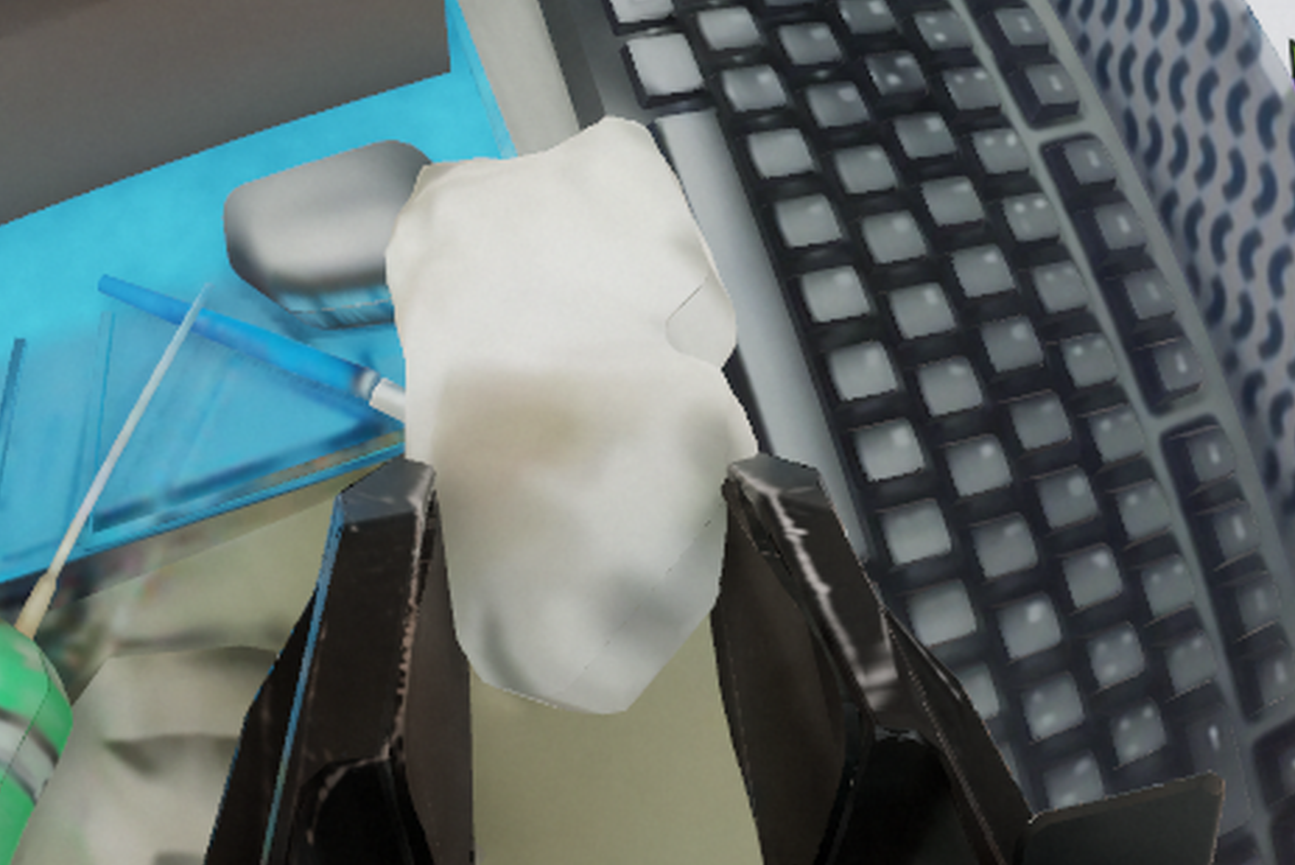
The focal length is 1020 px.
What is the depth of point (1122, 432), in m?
0.218
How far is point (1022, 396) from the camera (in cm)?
22.6
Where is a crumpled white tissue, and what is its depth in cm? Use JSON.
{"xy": [490, 281], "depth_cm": 9.6}
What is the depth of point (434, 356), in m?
0.094
